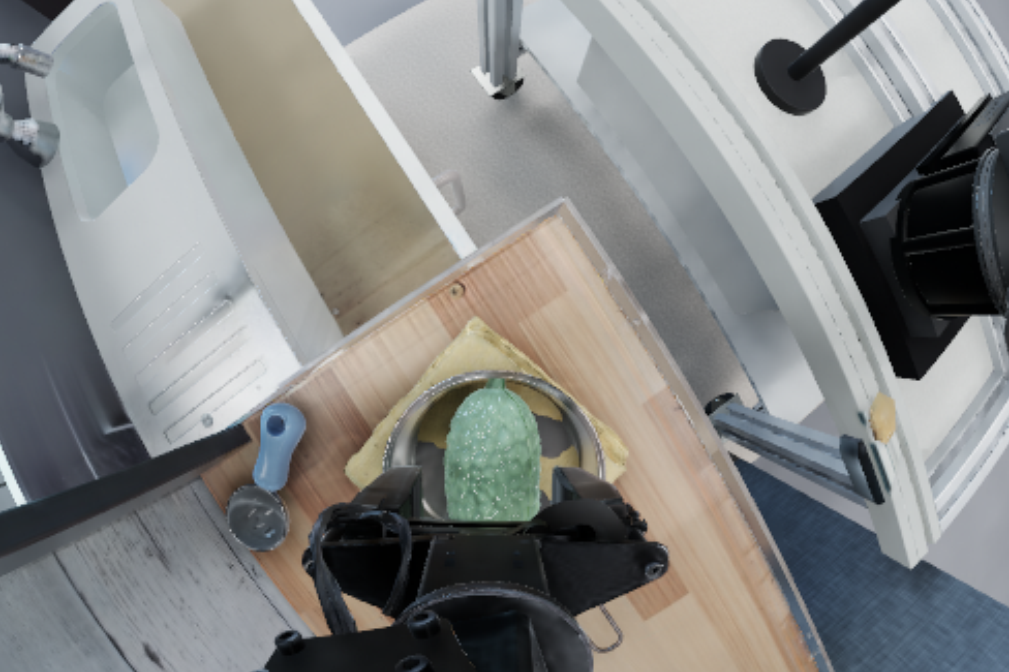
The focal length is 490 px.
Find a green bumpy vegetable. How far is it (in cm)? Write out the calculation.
Pixel: (482, 443)
Opposite edges: (447, 449), (541, 449)
Apparent size = 541 − 447 = 94 px
Physical size ≈ 3.9 cm
Distance from the camera = focal length × physical size ÷ apparent size = 490 × 3.9 ÷ 94 = 20.3 cm
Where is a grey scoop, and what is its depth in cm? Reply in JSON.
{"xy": [265, 509], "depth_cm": 23.4}
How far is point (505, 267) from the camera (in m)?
0.24
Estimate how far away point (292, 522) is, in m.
0.23
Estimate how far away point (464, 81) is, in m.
0.76
